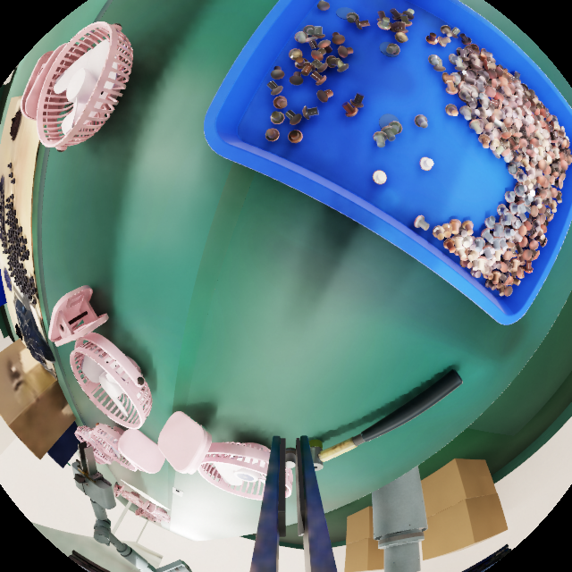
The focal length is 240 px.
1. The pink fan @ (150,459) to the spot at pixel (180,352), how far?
around 36.8 cm
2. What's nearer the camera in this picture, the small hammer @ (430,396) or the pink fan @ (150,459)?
the small hammer
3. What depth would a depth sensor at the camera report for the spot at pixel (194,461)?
around 23.7 cm
